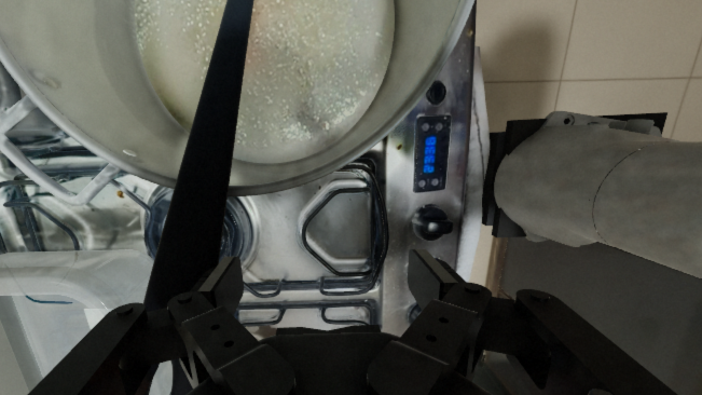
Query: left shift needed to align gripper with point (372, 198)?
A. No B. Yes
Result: A
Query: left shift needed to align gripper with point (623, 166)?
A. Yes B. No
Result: B
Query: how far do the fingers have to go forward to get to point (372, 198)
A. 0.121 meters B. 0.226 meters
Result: B
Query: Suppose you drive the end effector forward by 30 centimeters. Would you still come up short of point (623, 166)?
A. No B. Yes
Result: A
